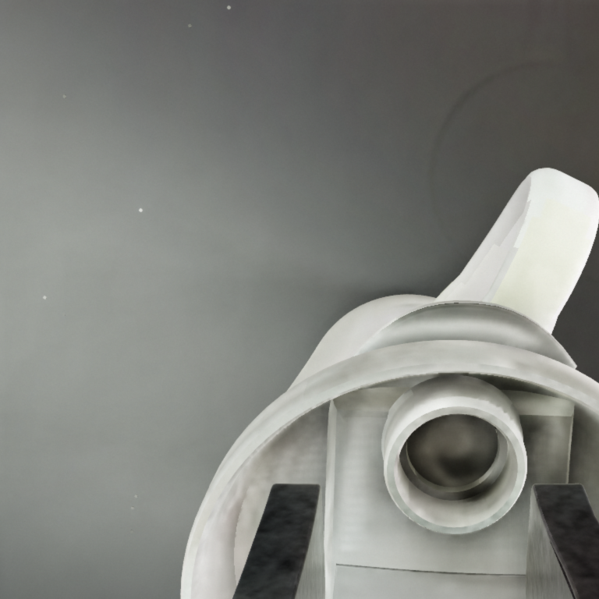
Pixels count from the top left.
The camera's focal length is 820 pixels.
sideways offset of the surface at (54, 338) from fingertips: left: 11.8 cm
lateral and vertical TCP move to the surface at (145, 74): left: 8.4 cm; up: 7.1 cm
gripper advance to level with the surface at (145, 74): 16.0 cm
